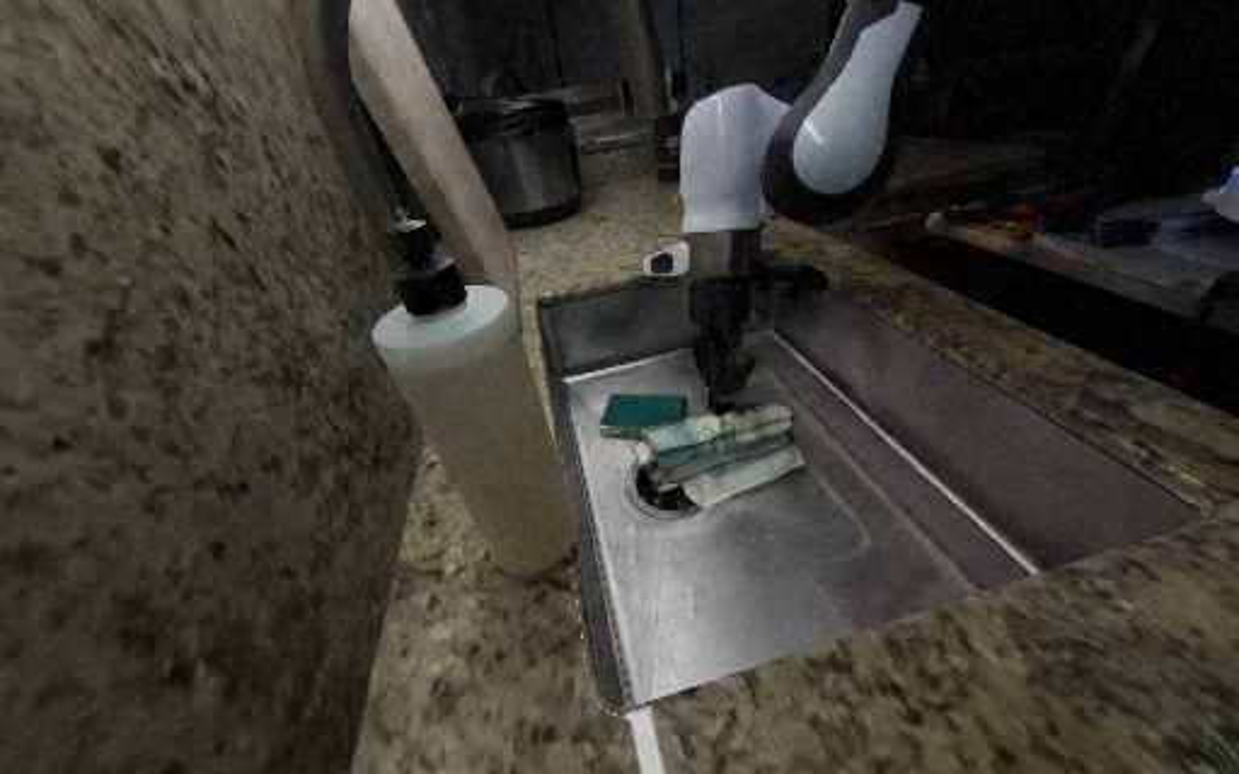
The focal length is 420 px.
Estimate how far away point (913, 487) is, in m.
0.470
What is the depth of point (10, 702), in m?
0.101
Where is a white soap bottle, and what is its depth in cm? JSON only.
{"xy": [502, 470], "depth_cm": 21.4}
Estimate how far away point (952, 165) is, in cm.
90.1
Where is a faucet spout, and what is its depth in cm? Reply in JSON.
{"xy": [371, 175], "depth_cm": 26.6}
